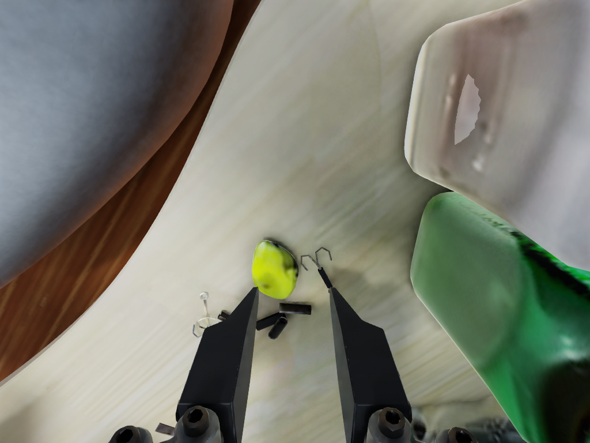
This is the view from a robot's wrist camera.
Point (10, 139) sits 15.6 cm from the camera.
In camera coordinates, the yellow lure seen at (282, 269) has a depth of 15.9 cm.
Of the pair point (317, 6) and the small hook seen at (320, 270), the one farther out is the small hook seen at (320, 270).
